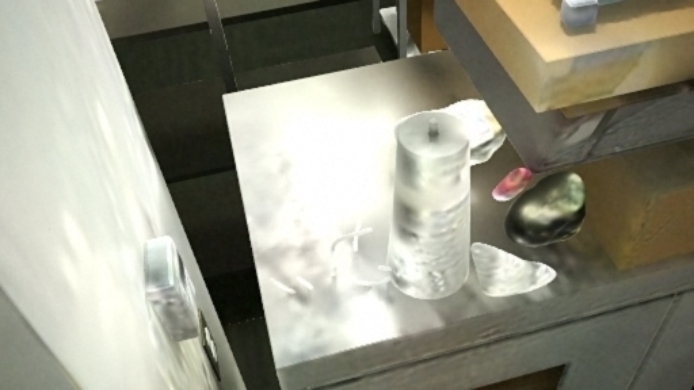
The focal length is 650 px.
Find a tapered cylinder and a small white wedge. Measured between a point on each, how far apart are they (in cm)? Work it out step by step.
Tapered cylinder: at (437, 213), depth ≈ 59.2 cm
Small white wedge: at (506, 268), depth ≈ 62.1 cm
Gap across the image ≈ 8.8 cm
Depth gap = 62.1 − 59.2 = 2.9 cm
Distance = √(gap across the image² + depth gap²) = √(8.8² + 2.9²) = 9.3 cm
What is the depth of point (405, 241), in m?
0.63
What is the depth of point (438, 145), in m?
0.56
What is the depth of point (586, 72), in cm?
49.8
